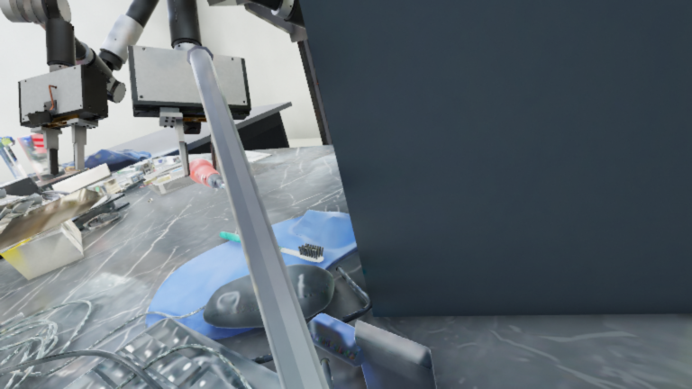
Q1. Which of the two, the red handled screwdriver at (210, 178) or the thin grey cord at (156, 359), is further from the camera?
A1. the red handled screwdriver

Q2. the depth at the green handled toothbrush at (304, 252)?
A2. 362 mm

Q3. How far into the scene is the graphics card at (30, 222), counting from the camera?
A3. 466 mm

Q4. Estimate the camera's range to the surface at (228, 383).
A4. 224 mm

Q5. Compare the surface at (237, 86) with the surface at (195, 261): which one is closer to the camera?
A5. the surface at (195, 261)

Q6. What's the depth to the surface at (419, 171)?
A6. 226 mm

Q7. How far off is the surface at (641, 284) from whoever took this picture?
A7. 222 mm

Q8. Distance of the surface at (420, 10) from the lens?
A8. 192 mm

